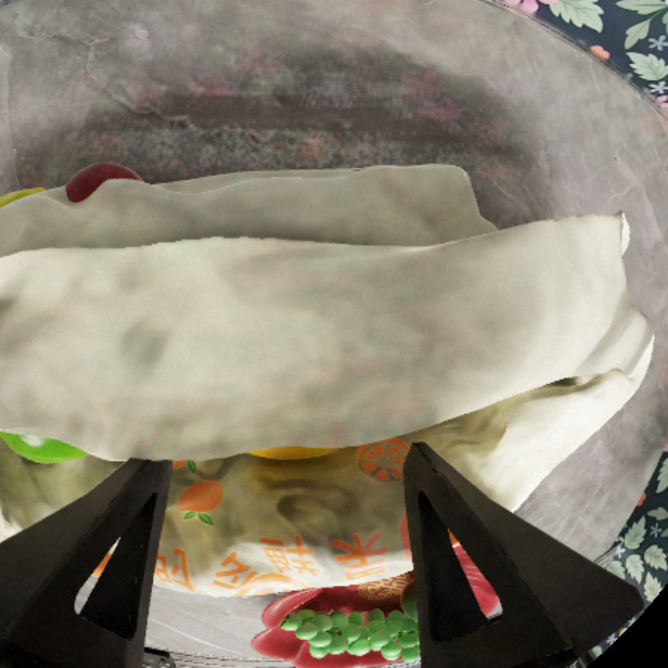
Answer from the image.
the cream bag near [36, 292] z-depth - 6.4 cm.
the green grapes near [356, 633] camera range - 22.1 cm.
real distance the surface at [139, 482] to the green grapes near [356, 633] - 28.7 cm.
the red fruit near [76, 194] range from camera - 10.2 cm.
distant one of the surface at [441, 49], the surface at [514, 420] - The surface at [441, 49].
